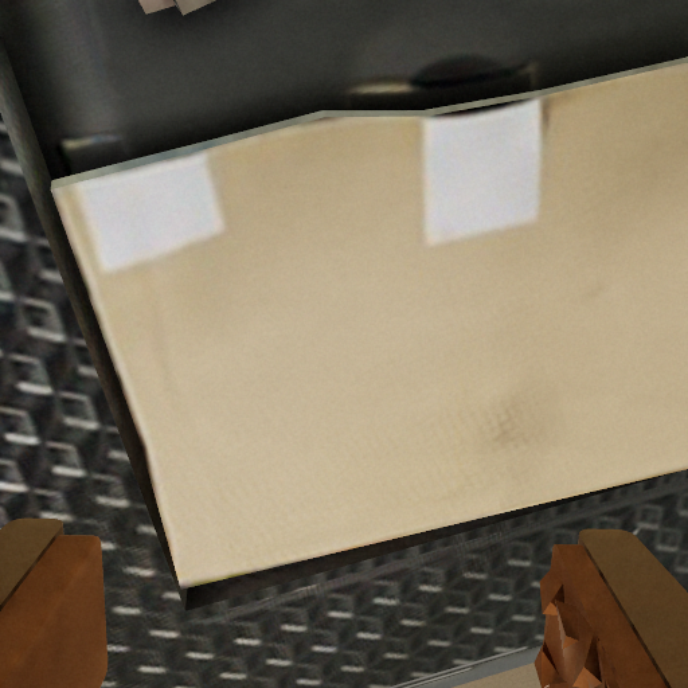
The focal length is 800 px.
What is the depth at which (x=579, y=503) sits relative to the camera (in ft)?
0.48

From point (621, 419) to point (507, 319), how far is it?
0.03 metres

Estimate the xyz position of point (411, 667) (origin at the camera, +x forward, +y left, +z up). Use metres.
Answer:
(0.158, -0.013, -0.064)

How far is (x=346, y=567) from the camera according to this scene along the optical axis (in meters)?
0.14

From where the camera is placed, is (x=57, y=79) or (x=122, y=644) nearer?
(x=57, y=79)

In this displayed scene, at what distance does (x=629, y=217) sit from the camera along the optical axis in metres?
0.12

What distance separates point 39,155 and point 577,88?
2.83 inches

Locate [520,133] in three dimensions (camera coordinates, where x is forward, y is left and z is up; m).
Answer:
(0.108, -0.024, 0.028)

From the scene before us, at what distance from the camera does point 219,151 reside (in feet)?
0.33

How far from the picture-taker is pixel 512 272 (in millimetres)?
117

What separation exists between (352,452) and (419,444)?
1.1 cm

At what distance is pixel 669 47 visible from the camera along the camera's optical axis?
0.12 metres

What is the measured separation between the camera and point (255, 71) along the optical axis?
0.11m

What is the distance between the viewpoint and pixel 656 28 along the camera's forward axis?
0.12 metres

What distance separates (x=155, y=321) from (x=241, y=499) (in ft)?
0.11

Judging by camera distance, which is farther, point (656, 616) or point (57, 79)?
point (57, 79)
